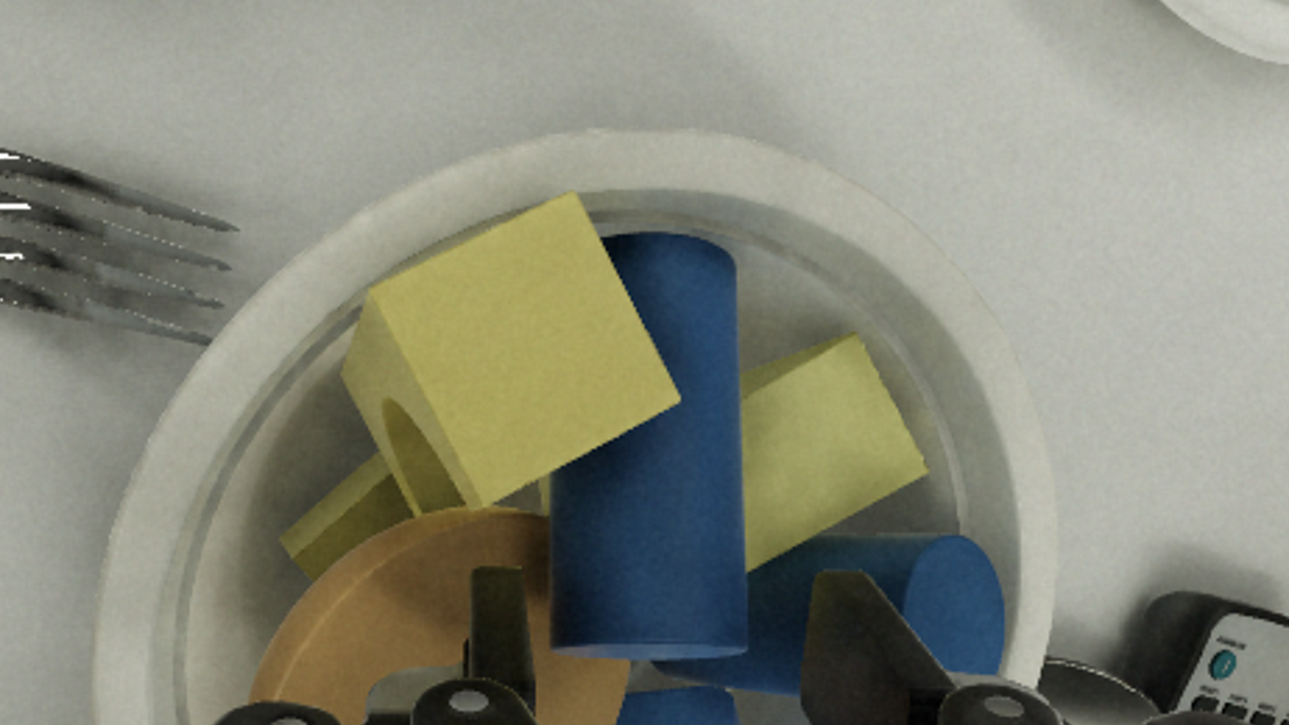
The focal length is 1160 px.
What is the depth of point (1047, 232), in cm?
24.8
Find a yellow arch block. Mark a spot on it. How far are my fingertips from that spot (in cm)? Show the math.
Where the fingertips would meet: at (659, 621), depth ≈ 17.1 cm
Yellow arch block: at (539, 380), depth ≈ 14.3 cm
Ahead = object depth - fingertip depth = 14.3 - 17.1 = -2.8 cm
Right of the fingertips ≈ -1.8 cm
Down from the fingertips ≈ -3.2 cm
Straight-line distance = sqrt(ahead^2 + right^2 + down^2) = sqrt((-2.8)^2 + (-1.8)^2 + (-3.2)^2) = 4.6 cm
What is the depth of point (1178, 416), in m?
0.273
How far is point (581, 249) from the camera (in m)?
0.145
